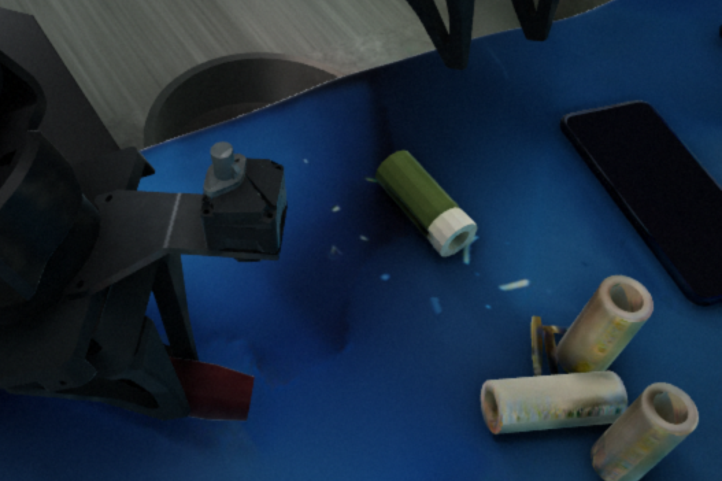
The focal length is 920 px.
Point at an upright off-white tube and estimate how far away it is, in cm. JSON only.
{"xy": [650, 433], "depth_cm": 41.7}
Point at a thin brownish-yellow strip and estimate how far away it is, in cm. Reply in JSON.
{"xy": [534, 328], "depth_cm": 50.9}
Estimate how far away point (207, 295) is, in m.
0.499
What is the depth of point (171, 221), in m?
0.322
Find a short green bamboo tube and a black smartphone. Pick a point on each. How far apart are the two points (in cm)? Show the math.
Short green bamboo tube: pixel (433, 210), depth ≈ 52.8 cm
Black smartphone: pixel (658, 169), depth ≈ 60.0 cm
Gap in the image plane ≈ 16.0 cm
Depth gap = 60.0 − 52.8 = 7.2 cm
Straight-line distance = √(gap in the image plane² + depth gap²) = √(16.0² + 7.2²) = 17.5 cm
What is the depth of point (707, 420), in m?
0.488
